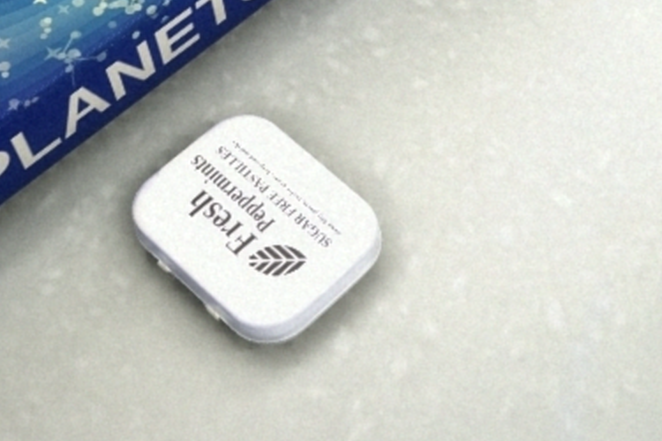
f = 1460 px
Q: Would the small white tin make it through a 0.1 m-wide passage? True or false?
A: true
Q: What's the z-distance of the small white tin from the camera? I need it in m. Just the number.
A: 0.389
